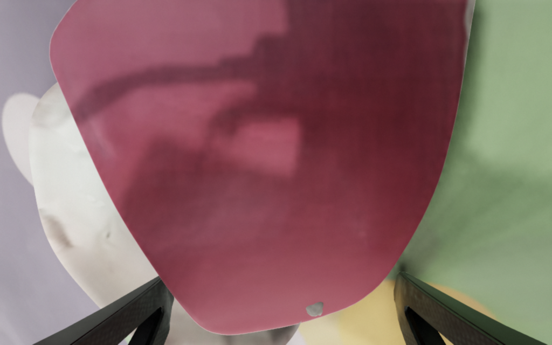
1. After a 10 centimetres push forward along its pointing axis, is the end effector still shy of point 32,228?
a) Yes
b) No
b) No
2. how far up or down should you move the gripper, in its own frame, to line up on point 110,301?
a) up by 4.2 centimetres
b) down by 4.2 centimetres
b) down by 4.2 centimetres
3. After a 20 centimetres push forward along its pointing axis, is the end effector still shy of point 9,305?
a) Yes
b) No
b) No
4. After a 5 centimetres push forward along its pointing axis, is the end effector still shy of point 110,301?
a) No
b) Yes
a) No
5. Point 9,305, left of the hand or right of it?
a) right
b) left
b) left
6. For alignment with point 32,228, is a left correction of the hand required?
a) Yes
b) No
a) Yes
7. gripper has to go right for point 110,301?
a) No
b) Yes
a) No
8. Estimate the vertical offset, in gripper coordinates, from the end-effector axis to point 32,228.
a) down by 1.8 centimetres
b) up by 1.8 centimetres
a) down by 1.8 centimetres
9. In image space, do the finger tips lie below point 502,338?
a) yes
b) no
b) no
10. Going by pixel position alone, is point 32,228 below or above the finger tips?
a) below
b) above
b) above
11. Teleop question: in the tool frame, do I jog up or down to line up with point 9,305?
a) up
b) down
b) down
